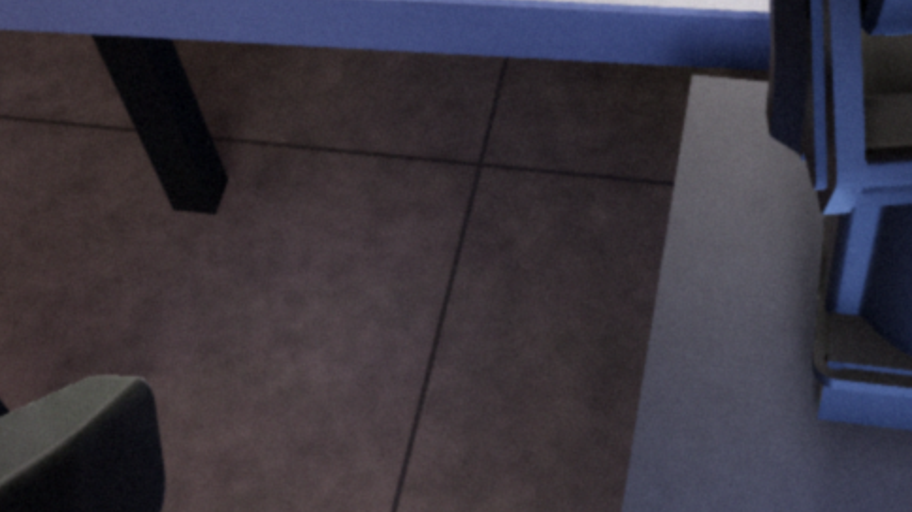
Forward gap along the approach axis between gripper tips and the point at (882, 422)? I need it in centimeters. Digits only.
19.7
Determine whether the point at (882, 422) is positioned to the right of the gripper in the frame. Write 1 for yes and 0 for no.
1
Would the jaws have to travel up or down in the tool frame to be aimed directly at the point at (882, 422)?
down
